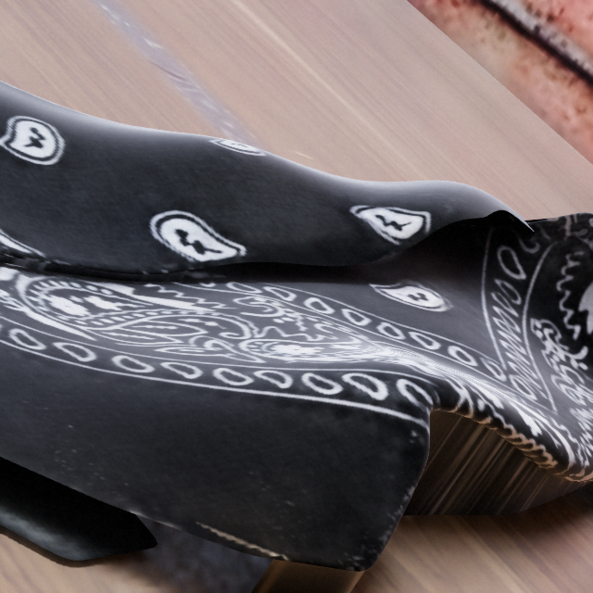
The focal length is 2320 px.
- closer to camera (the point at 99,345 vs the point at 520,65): point at 99,345
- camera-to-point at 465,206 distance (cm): 63
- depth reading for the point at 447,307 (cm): 61
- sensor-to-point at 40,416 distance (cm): 45
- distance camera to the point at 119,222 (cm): 56
